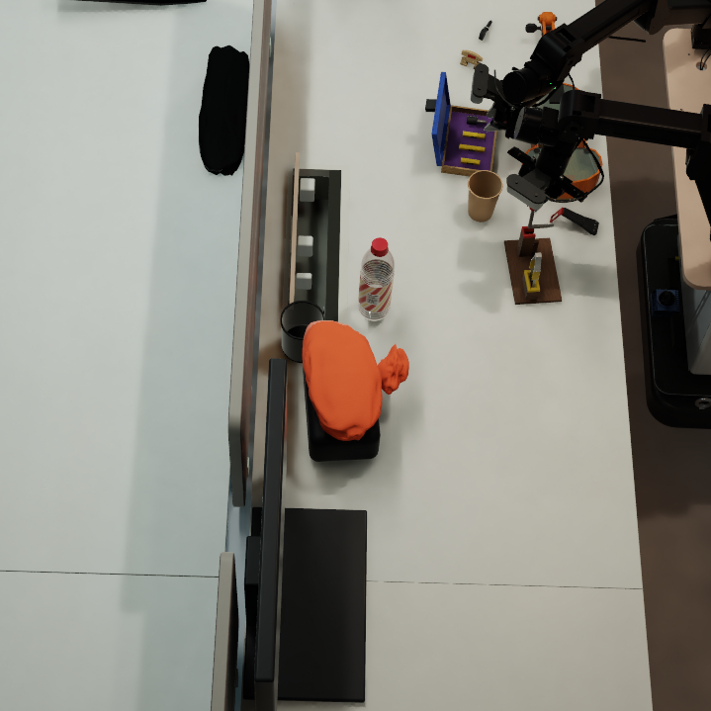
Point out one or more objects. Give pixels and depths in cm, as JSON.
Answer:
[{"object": "clear water bottle", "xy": [369, 303], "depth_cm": 306.0}, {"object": "brown paper cup", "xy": [482, 196], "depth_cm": 326.2}]

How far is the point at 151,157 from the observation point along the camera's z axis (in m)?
3.302

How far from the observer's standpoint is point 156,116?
11.015ft

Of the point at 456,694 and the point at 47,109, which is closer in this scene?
the point at 456,694

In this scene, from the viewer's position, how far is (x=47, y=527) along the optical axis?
2876mm

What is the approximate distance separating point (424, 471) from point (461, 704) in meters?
0.449

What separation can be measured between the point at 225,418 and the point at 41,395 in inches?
13.93

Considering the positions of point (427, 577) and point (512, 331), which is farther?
point (512, 331)

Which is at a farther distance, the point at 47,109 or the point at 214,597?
the point at 47,109

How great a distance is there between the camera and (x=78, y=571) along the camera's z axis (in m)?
2.837

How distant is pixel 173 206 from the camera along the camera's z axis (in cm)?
324.3

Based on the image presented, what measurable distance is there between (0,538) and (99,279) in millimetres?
574

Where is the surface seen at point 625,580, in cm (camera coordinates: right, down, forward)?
(48.6, 40.6, 286.9)

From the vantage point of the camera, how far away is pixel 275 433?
2541mm

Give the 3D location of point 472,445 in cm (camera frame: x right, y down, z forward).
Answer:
(21.9, 16.9, 299.5)

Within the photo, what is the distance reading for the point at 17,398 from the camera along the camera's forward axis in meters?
3.007

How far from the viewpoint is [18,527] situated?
9.430 feet

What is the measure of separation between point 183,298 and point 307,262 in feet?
1.012
